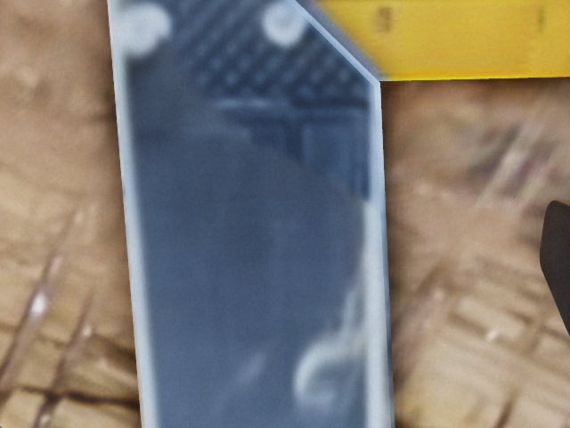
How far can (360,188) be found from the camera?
111mm

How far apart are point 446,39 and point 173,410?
0.259 feet

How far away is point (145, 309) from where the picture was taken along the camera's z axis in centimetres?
11.5

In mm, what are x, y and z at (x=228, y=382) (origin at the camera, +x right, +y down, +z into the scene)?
(-10, 30, 119)

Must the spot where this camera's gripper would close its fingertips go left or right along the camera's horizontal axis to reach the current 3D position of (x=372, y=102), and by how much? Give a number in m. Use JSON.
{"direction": "right", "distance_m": 0.018}

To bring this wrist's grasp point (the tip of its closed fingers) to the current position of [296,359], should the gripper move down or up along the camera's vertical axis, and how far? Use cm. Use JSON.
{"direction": "down", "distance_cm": 2.2}

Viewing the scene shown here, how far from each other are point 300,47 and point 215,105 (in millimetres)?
16

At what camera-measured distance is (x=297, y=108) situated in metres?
0.108

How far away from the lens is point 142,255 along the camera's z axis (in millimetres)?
113

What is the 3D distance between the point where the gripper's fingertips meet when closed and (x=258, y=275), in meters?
0.013

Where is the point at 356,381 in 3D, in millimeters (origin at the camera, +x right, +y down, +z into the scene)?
(13, 29, 119)

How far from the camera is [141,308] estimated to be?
115 millimetres

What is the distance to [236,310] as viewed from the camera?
0.379 ft

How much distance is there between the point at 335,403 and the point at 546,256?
0.148ft

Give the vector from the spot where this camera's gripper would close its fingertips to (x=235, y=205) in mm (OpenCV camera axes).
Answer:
(-4, -5, 8)

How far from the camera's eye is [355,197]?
111mm

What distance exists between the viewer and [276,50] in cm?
10.5

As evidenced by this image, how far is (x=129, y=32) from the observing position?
4.09 inches

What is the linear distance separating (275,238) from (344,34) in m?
0.035

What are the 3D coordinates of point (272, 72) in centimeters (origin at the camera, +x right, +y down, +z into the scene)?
(-0.2, -2.2, 10.6)

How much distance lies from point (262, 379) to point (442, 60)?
0.062 m
